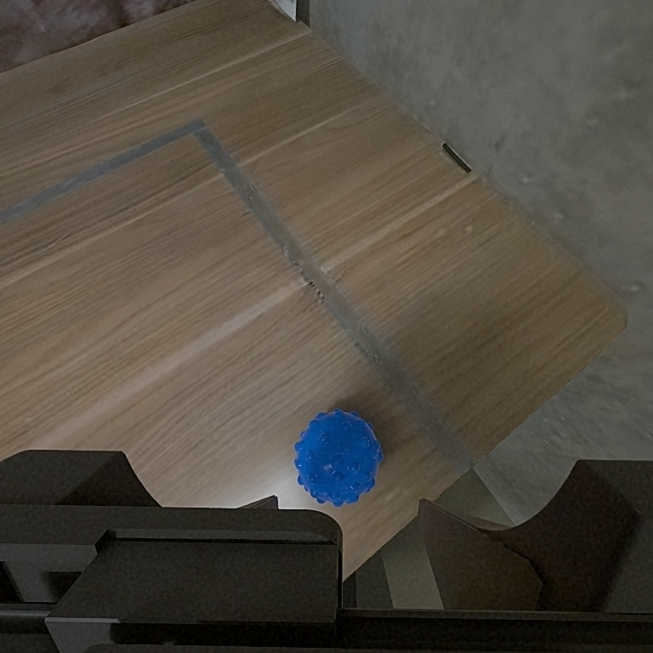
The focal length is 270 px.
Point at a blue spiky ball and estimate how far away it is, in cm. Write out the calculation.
Position in the image: (325, 454)
Edges: (308, 426), (370, 489)
Span in the image = √((370 - 308)² + (489 - 426)²) = 88 px
Real span ≈ 5.7 cm
Distance = focal length · real span / span in the image = 270 · 5.7 / 88 = 17.5 cm
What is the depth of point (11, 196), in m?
0.307
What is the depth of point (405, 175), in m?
0.314
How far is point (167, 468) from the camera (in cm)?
21.9
